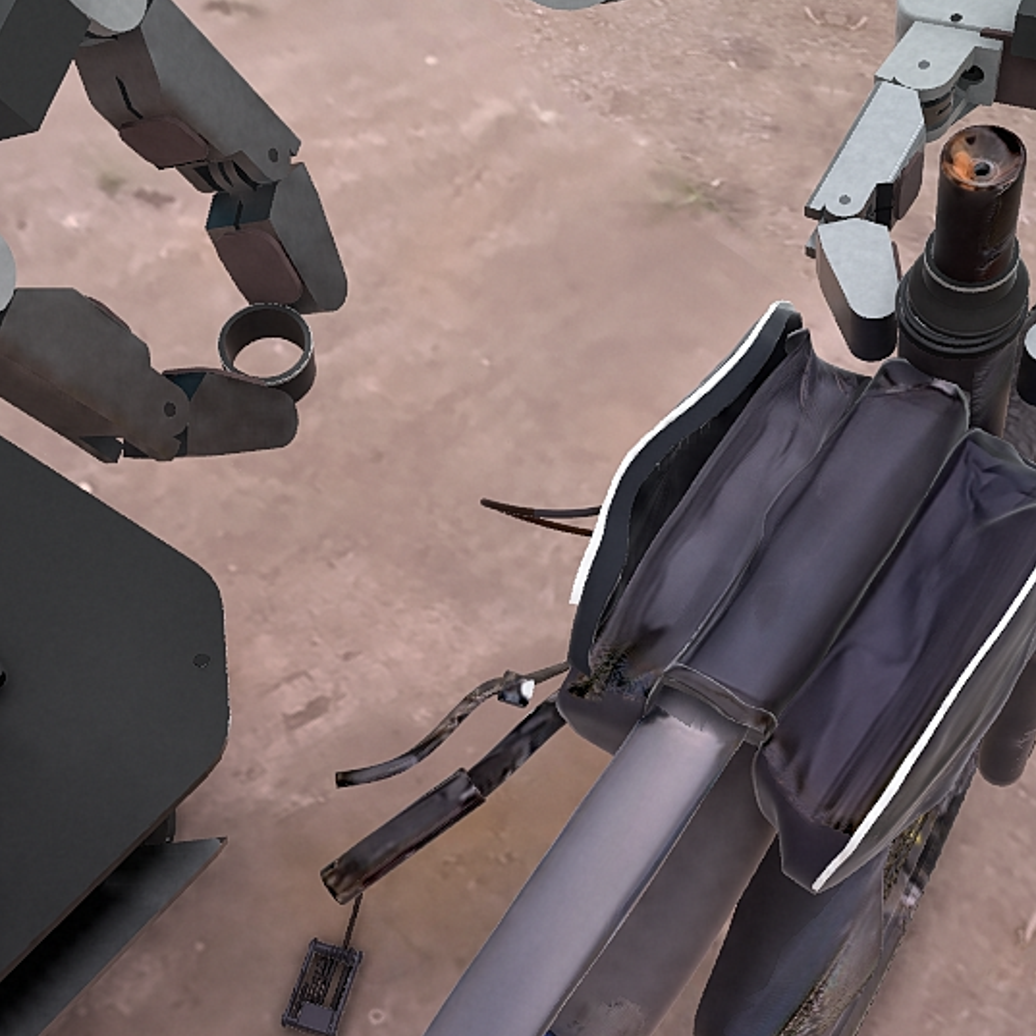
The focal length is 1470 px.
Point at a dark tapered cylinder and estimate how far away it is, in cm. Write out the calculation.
Position in the image: (994, 307)
Edges: (908, 280), (1029, 286)
Apparent size = sqrt((1029 - 908)^2 + (286 - 280)^2) = 121 px
Physical size ≈ 4.5 cm
Depth = focal length * physical size / apparent size = 1470 * 4.5 / 121 = 54.7 cm
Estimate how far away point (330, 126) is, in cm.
206.3
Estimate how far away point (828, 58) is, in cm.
230.8
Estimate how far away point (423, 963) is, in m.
1.269
